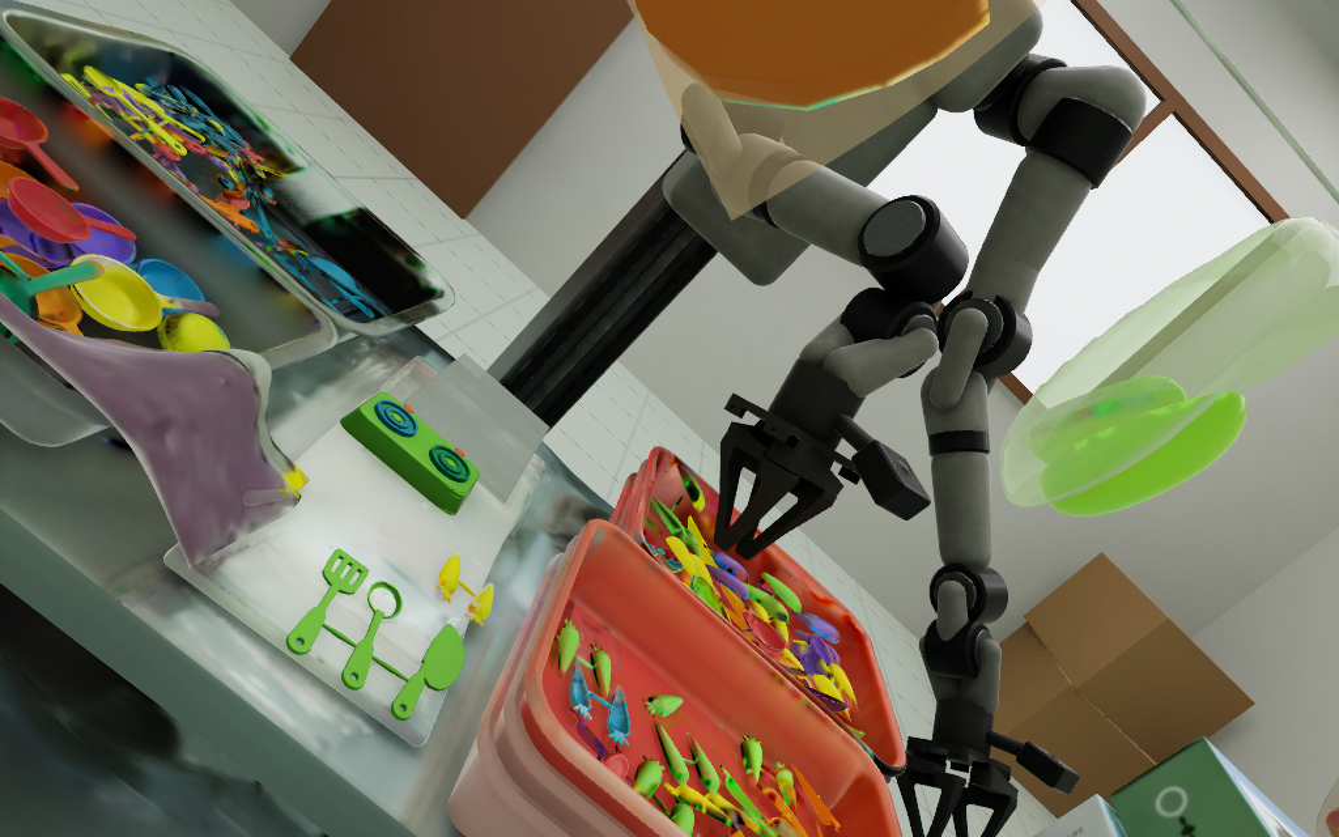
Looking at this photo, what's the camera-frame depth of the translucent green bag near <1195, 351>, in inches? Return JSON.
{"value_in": 11.8}
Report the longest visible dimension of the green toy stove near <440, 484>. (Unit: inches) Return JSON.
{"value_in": 3.4}
